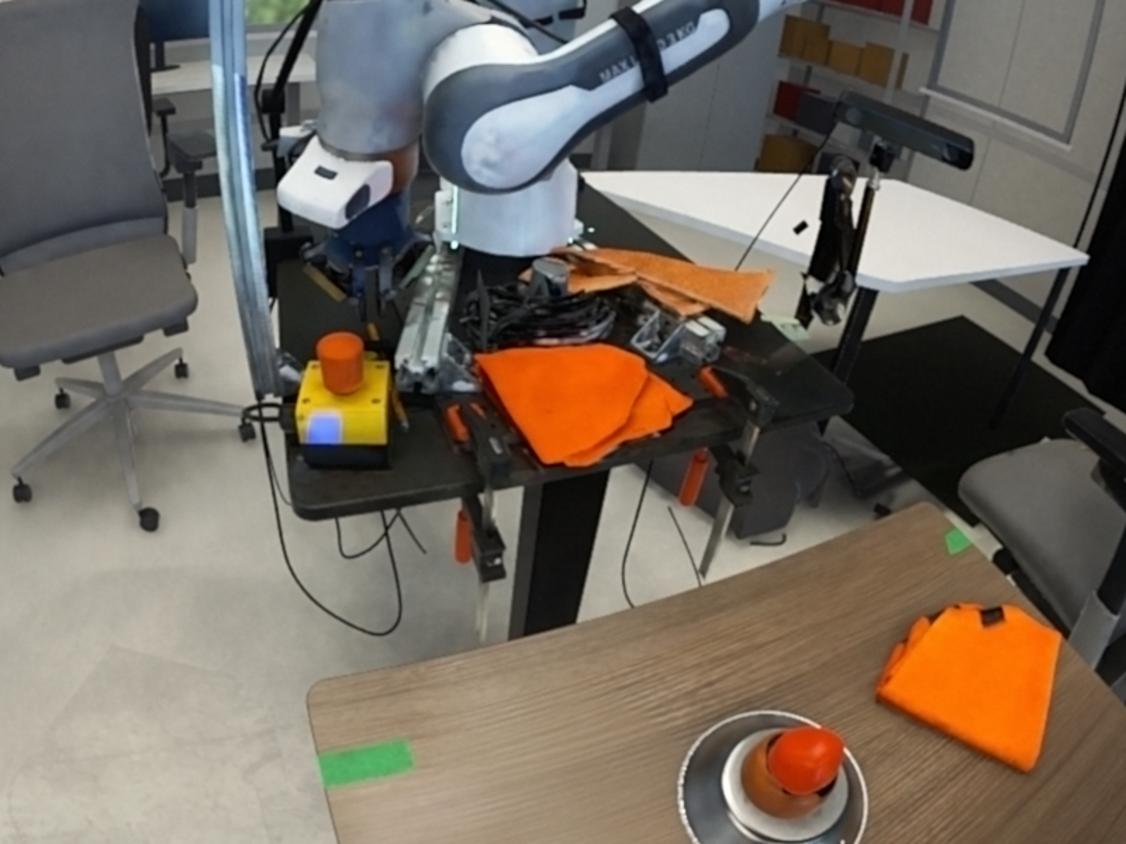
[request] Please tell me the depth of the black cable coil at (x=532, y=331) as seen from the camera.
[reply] 65.6 cm.
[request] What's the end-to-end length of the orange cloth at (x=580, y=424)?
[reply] 18.4 cm.
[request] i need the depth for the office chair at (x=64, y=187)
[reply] 123.8 cm.
